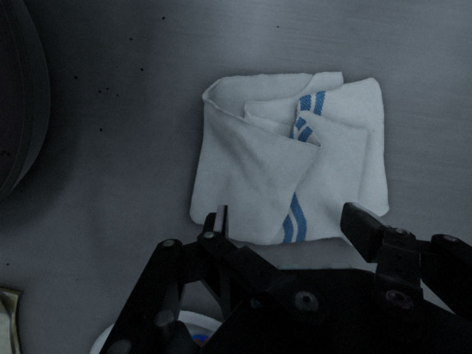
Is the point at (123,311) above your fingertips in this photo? No
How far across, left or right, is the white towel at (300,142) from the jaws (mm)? Right 21 millimeters
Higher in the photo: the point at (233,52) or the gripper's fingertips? The point at (233,52)
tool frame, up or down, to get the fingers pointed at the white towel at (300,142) Up
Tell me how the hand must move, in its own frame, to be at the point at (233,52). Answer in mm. Left 36 millimeters, up 123 millimeters, forward 85 millimeters
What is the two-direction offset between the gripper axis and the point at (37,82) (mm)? Left 187 millimeters, up 92 millimeters
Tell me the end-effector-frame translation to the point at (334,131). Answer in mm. Right 59 millimeters, up 52 millimeters, forward 64 millimeters
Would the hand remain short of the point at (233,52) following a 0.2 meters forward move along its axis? No
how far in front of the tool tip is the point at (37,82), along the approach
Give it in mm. Approximately 36 millimeters
